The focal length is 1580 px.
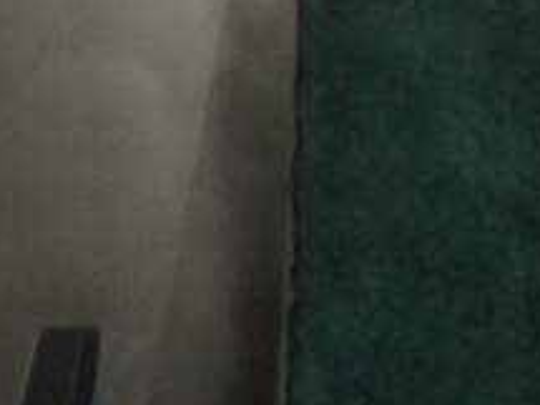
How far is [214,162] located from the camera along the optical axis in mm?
216

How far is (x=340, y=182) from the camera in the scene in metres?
0.20

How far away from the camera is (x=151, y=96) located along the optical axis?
0.699 feet

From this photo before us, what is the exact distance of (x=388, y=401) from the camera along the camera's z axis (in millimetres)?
206

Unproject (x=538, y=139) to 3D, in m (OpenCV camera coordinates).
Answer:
(0.033, -0.008, 0.195)

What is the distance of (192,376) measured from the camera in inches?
8.90

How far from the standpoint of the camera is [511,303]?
20.3cm

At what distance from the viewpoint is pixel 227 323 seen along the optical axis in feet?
0.73

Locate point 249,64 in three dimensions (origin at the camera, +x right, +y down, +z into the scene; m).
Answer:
(-0.003, -0.019, 0.212)

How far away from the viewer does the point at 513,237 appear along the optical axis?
0.20m

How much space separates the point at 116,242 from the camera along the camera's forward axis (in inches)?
8.64

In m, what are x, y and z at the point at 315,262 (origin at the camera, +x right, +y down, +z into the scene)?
(0.006, 0.008, 0.199)
